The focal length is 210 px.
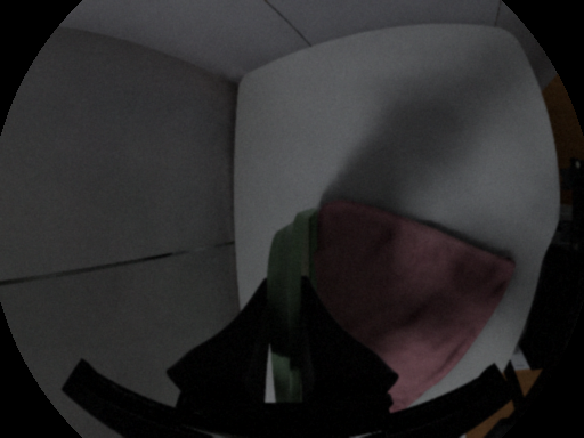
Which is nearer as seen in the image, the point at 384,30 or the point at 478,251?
the point at 478,251

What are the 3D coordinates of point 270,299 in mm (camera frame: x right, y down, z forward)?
(-9, 34, 84)

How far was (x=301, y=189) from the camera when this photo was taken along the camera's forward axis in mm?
357

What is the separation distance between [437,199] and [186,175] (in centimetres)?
43.2

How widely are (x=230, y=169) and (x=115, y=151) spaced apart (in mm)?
269

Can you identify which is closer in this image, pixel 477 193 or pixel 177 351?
pixel 477 193

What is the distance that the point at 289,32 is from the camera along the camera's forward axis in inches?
11.47

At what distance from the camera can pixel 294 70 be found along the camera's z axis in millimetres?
346

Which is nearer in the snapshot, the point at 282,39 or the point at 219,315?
the point at 282,39

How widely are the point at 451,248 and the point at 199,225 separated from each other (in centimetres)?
43.4

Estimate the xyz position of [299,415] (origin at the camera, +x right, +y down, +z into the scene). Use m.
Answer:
(0.002, 0.044, 0.032)

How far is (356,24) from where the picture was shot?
10.07 inches

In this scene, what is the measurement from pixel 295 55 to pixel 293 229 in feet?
1.40

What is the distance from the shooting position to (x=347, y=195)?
1.029 ft

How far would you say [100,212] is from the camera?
22.6 centimetres

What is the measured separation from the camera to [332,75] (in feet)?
1.01

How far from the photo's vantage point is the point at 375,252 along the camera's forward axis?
0.924ft
